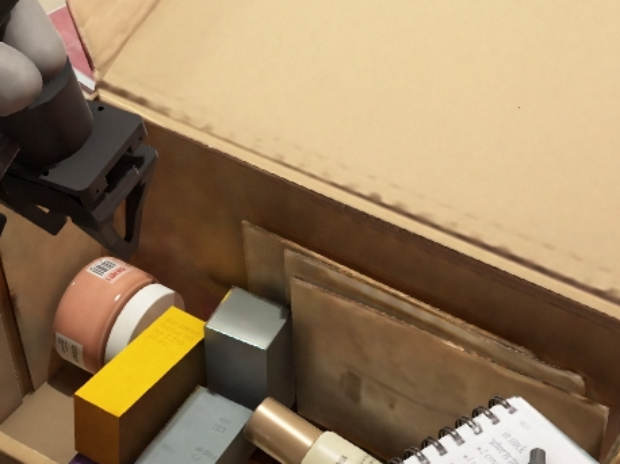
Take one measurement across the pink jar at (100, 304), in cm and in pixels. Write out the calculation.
Physical size ≈ 9.0 cm
Edge pixels: (65, 359), (127, 263)
Apparent size = √((127 − 65)² + (359 − 263)²) = 114 px
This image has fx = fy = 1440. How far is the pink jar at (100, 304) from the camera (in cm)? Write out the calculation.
Distance = focal length × physical size ÷ apparent size = 1440 × 9.0 ÷ 114 = 113.7 cm
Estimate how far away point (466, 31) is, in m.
1.08
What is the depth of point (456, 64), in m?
1.06
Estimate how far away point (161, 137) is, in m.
1.05
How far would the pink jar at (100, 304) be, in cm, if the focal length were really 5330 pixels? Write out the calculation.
Distance = focal length × physical size ÷ apparent size = 5330 × 9.0 ÷ 114 = 420.8 cm
